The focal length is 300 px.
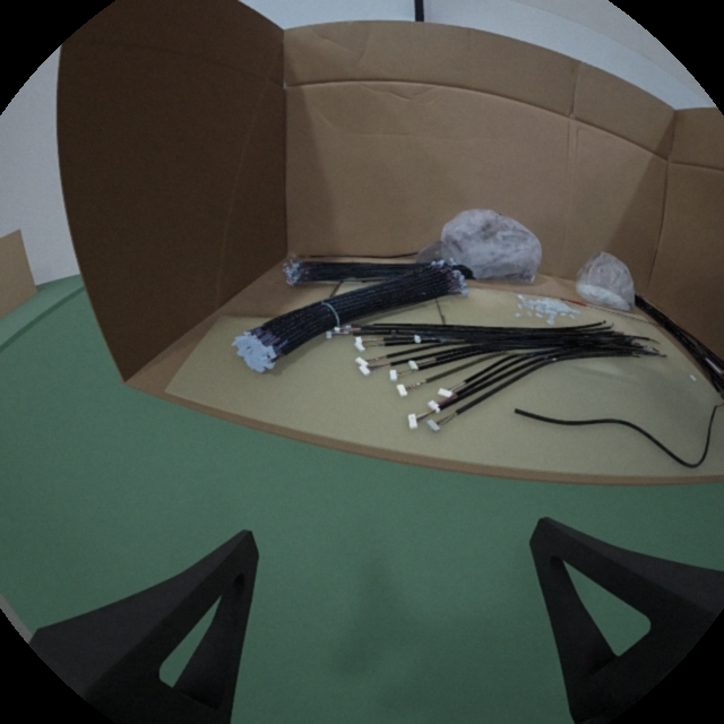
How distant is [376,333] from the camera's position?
39.3cm

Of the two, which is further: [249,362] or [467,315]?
[467,315]

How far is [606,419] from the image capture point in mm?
250

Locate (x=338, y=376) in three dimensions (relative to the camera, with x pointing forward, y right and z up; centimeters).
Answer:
(32.7, -2.5, -1.5)

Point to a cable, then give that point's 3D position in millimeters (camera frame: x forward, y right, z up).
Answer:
(436, 428), at (256, 65, -58)

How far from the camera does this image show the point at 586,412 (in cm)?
26.8

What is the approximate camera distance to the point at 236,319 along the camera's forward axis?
0.444 meters

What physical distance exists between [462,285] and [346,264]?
224 mm

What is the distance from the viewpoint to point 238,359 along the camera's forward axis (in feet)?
1.160

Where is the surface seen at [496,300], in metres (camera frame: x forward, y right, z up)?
(0.509, 0.246, 0.113)

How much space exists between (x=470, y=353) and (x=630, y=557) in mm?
321

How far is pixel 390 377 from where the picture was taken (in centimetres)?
31.8

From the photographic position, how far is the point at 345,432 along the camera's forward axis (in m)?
0.260

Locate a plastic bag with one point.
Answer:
(487, 231)

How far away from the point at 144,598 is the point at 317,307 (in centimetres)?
36.4

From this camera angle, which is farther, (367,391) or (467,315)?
(467,315)

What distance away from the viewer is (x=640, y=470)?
19.5 centimetres

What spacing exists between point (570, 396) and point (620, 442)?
84 millimetres

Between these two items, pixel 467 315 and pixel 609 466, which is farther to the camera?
pixel 467 315
